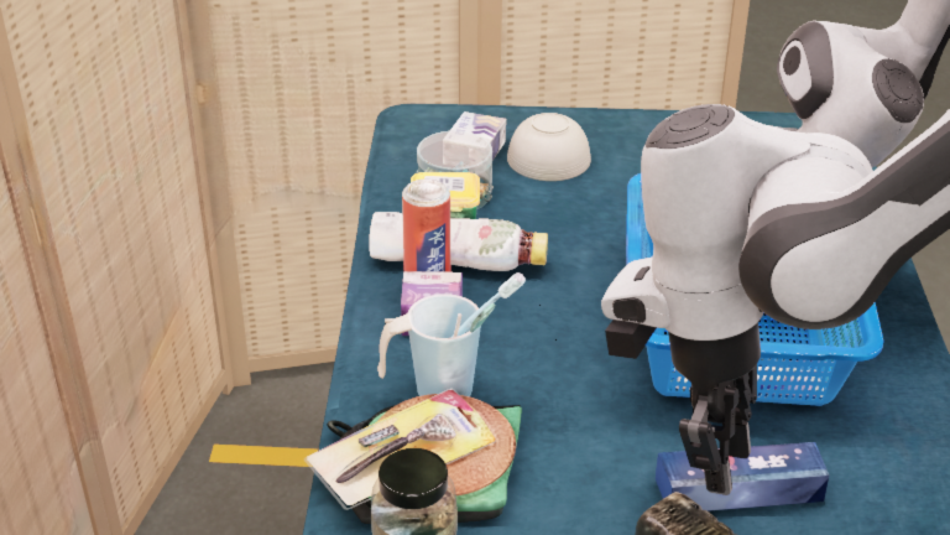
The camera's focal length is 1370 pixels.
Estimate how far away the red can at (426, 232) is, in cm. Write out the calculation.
Real size ≈ 11.1 cm
Opposite edges: (426, 178), (426, 272)
Size in the image = 272 − 178 = 94 px
Distance = focal length × real size ÷ size in the image = 1370 × 11.1 ÷ 94 = 161.8 cm
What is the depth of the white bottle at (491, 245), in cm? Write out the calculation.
Real size ≈ 6.2 cm
Opposite edges: (491, 219), (491, 269)
Size in the image = 269 − 219 = 50 px
Distance = focal length × real size ÷ size in the image = 1370 × 6.2 ÷ 50 = 169.9 cm
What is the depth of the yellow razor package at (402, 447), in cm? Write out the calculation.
Real size ≈ 18.1 cm
Opposite edges: (323, 484), (477, 413)
Size in the image = √((477 − 323)² + (484 − 413)²) = 170 px
Distance = focal length × real size ÷ size in the image = 1370 × 18.1 ÷ 170 = 145.9 cm
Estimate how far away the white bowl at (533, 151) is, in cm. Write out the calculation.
Real size ≈ 10.9 cm
Opposite edges: (509, 146), (588, 146)
Size in the image = 588 − 509 = 79 px
Distance = focal length × real size ÷ size in the image = 1370 × 10.9 ÷ 79 = 189.0 cm
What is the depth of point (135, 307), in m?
2.261
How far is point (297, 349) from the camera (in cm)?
270.8
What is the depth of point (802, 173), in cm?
101.5
